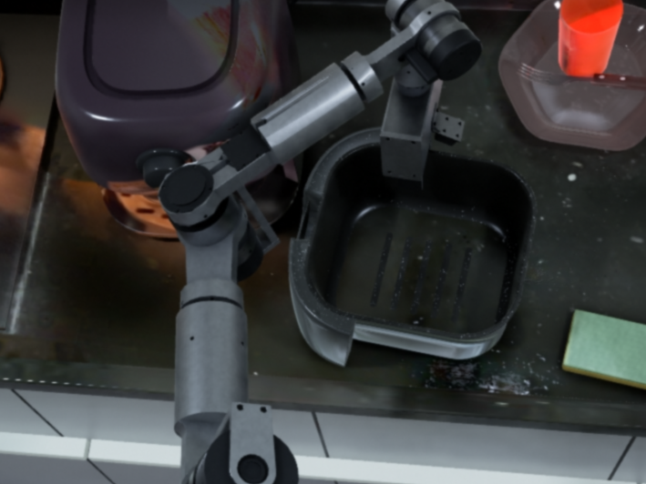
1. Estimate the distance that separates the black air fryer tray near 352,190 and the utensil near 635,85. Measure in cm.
38
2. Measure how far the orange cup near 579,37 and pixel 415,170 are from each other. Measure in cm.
31
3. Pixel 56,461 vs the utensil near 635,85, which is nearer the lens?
utensil near 635,85
